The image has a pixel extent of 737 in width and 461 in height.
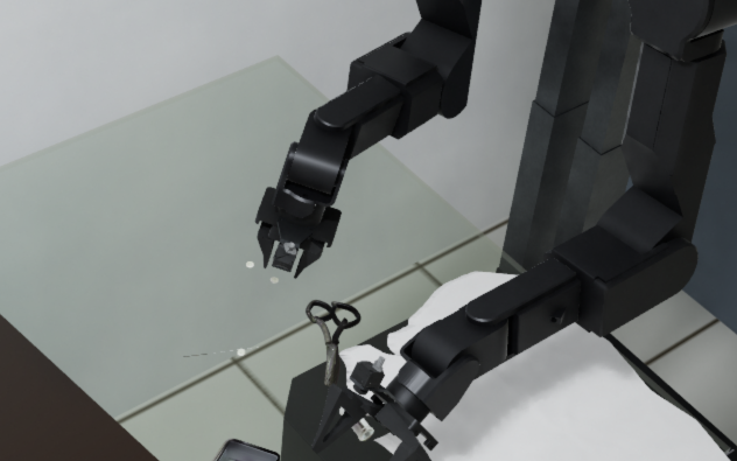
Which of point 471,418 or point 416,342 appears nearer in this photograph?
point 416,342

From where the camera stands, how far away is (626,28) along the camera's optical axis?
198.6 cm

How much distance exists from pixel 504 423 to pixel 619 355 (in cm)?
21.3

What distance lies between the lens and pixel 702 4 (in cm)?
167.7

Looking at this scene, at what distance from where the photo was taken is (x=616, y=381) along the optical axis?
2.03 meters

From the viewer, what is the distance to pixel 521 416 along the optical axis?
1965 millimetres

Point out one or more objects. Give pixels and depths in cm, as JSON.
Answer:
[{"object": "black handled scissors", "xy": [330, 356], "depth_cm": 202.5}]

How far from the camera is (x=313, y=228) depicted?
1.98 meters

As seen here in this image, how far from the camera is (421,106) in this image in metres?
2.08

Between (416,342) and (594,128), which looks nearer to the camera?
(416,342)

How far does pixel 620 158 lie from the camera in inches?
85.01

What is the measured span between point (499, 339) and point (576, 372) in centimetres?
26.2

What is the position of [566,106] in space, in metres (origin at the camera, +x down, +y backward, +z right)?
(-0.172, -2.177, 0.276)

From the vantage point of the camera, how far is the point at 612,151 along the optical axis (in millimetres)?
2133

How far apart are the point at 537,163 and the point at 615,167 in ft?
0.42

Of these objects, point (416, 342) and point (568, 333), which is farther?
point (568, 333)

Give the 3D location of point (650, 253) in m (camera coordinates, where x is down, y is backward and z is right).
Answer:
(0.028, -1.870, 0.337)

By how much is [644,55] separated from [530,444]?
1.644ft
